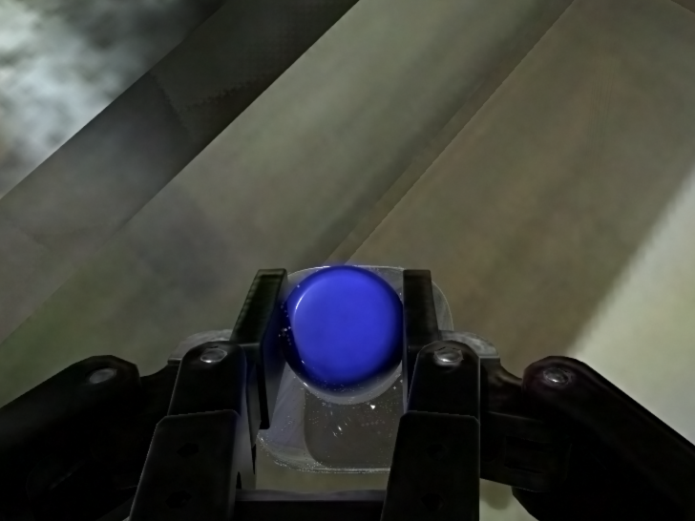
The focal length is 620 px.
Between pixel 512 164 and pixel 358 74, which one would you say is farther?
pixel 512 164

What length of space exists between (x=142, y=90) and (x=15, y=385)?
0.336 feet

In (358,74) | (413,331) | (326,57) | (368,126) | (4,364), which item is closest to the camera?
(413,331)

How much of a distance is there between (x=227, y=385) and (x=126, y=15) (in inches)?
3.52

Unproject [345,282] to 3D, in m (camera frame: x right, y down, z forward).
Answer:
(0.000, 0.005, 0.146)

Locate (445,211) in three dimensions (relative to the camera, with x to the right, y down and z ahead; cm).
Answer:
(5.7, -2.9, 35.8)

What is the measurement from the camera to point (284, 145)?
0.229 m

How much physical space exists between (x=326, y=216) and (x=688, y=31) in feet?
0.925

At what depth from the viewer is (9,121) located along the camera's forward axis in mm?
133

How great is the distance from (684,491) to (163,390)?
0.086m

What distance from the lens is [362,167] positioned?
0.316 metres

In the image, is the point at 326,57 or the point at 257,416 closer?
the point at 257,416

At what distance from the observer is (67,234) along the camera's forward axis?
15.0 centimetres

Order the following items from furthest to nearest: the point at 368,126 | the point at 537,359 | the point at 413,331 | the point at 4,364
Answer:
the point at 537,359
the point at 368,126
the point at 4,364
the point at 413,331

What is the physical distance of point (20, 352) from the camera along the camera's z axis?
7.06 inches

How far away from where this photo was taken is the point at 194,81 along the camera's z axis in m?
0.151

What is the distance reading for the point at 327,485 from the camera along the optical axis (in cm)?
31.1

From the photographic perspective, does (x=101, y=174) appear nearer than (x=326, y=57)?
Yes

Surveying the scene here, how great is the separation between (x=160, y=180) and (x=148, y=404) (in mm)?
72

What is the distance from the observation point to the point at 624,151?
0.366 m

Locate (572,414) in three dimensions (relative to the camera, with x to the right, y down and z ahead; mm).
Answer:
(36, 25, 99)

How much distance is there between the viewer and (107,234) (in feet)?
0.533
